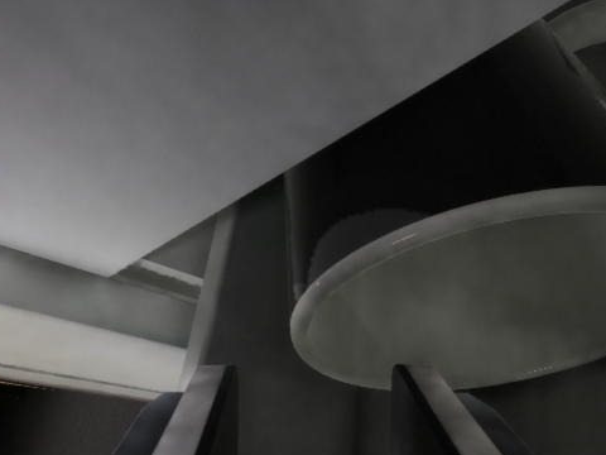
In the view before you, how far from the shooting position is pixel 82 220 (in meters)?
0.10

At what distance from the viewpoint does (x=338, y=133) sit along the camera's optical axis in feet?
0.20

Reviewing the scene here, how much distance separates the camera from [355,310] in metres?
0.12

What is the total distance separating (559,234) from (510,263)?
0.02 metres

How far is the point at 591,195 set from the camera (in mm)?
56

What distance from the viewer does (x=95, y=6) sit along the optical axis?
0.05m

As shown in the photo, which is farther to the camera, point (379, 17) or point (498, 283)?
point (498, 283)

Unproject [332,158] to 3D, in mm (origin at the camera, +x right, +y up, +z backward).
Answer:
(6, 13, -80)

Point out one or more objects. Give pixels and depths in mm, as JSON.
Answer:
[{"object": "cupboard door", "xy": [30, 321], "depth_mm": 148}]

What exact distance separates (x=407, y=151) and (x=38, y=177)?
0.244 feet

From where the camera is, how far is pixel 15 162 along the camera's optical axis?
8.1cm

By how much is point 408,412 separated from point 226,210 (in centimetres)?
10.1

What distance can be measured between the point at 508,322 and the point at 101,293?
132 mm

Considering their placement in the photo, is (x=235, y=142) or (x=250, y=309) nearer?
(x=235, y=142)

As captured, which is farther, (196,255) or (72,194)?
(196,255)

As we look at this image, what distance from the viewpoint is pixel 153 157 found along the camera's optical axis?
73 mm

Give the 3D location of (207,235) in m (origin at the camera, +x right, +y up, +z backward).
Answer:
(-0.039, -0.003, -0.170)

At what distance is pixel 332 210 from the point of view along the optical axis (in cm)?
7.4
